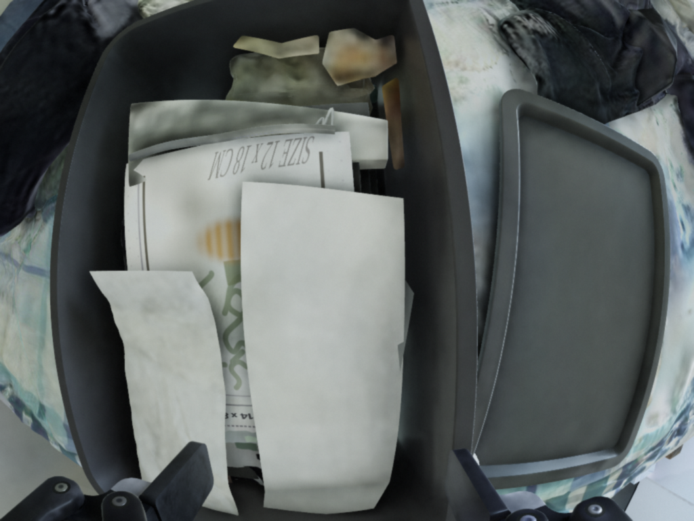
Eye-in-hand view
The forward offset of the white paper seen at <193, 387> from the gripper's fingertips along the gripper's axis is 2 inches.
The forward offset of the dark grey box lid seen at <615, 249> from the gripper's fingertips along the gripper's axis is 4 inches.
The forward offset of the point at <143, 96> from the gripper's fingertips along the gripper's axis is 3 inches.
The forward offset of the point at <431, 54> from the gripper's fingertips along the gripper's axis is 1 inch.
The forward offset of the point at <480, 392> from the gripper's fingertips along the gripper's axis is 4 inches.
